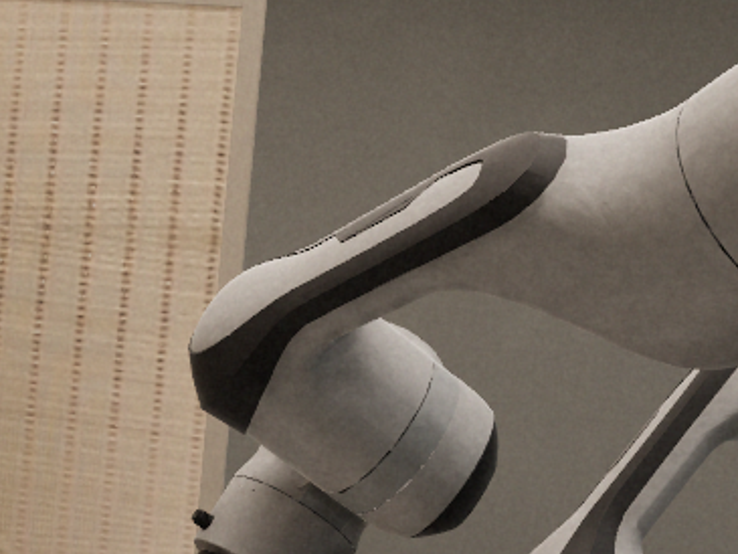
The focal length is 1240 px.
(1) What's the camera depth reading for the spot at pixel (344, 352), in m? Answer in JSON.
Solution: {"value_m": 0.646}
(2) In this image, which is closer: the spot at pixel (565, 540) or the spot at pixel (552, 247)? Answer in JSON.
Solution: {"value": "spot at pixel (552, 247)"}
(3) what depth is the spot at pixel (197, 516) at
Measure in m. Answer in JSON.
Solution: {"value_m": 0.738}
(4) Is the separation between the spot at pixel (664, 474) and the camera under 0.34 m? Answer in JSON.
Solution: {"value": false}
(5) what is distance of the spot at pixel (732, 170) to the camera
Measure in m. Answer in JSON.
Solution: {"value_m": 0.480}
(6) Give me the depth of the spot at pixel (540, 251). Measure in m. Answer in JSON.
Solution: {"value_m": 0.533}
